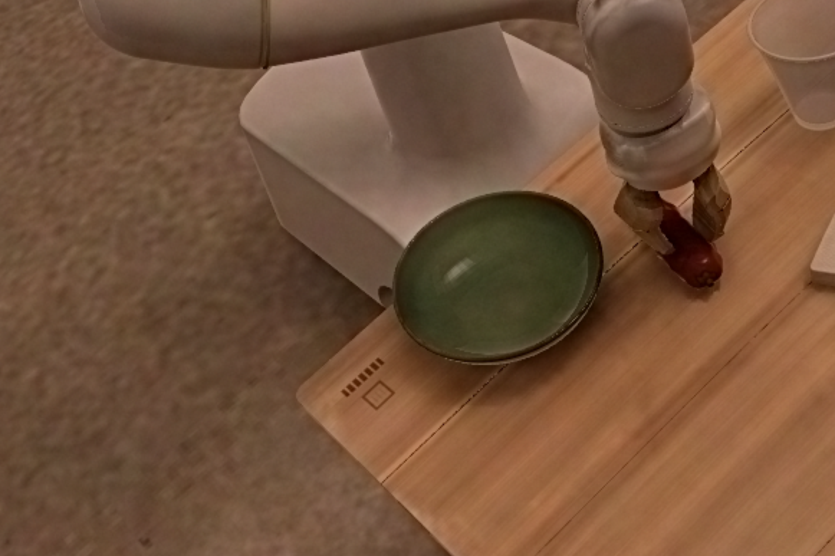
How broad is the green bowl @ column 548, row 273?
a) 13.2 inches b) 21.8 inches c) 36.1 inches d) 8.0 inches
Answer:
d
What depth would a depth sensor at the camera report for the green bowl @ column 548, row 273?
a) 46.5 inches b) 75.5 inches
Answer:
a
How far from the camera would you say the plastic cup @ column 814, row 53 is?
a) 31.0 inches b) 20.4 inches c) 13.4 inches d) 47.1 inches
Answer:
d
